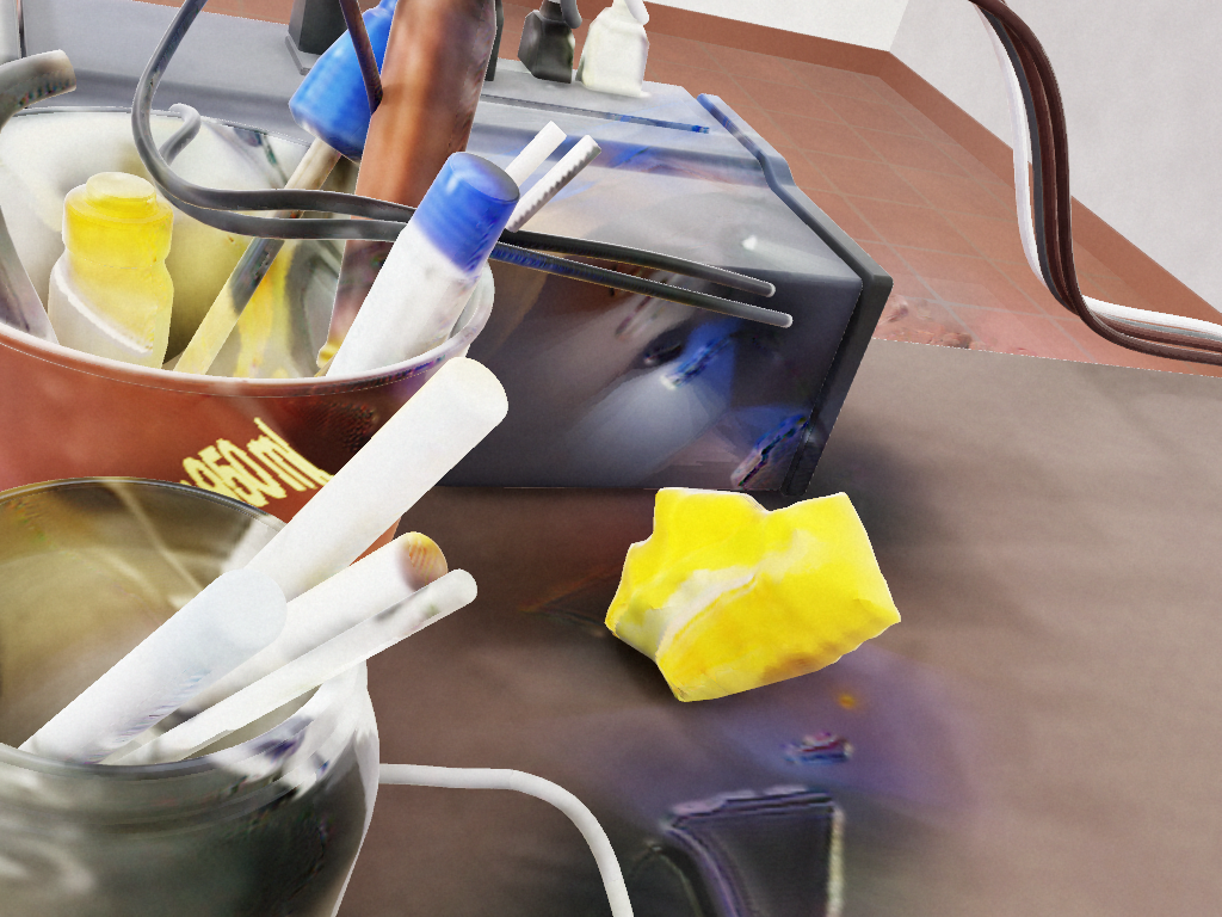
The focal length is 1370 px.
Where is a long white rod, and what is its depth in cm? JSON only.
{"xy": [468, 400], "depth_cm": 19.8}
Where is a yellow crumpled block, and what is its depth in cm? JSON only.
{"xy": [787, 590], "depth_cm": 35.4}
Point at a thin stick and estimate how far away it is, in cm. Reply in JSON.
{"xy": [561, 176], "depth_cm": 31.6}
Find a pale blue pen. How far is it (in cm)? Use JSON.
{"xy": [183, 666], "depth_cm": 14.7}
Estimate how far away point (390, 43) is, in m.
0.326
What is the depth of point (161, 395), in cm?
25.1
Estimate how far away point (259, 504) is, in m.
0.275
